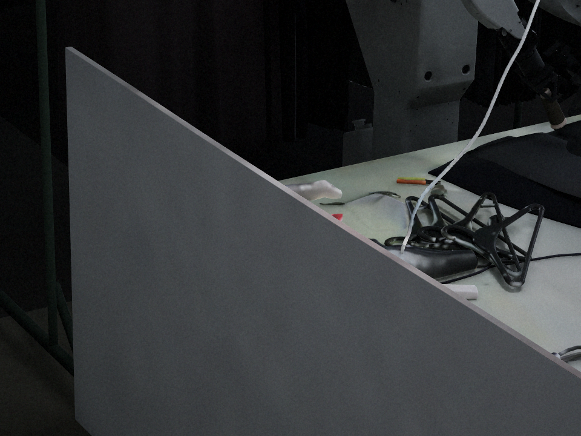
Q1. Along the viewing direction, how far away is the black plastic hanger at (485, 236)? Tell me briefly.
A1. About 4.07 metres.

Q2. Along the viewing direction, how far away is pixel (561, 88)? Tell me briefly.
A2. Approximately 5.57 metres.

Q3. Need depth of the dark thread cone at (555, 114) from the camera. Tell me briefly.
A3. 4.52 metres.

